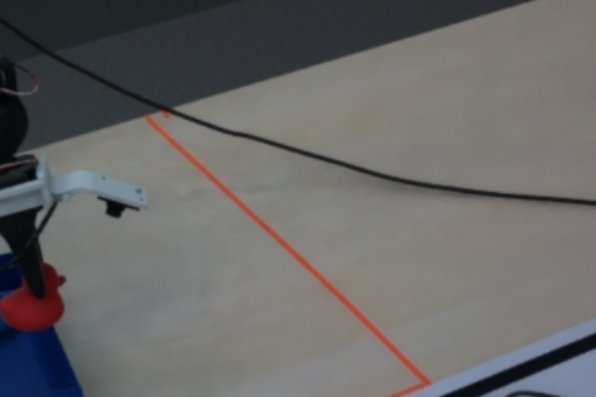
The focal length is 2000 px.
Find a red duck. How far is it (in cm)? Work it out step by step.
Position in the image: (41, 310)
Endpoints: (13, 326), (64, 275)
Span in pixels = √((64 - 13)² + (326 - 275)²) = 72 px
True span ≈ 5.4 cm
Distance = focal length × true span / span in pixels = 2000 × 5.4 / 72 = 150.0 cm
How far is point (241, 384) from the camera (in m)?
1.54
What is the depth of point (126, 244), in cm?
171.4
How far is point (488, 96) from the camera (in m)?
1.90
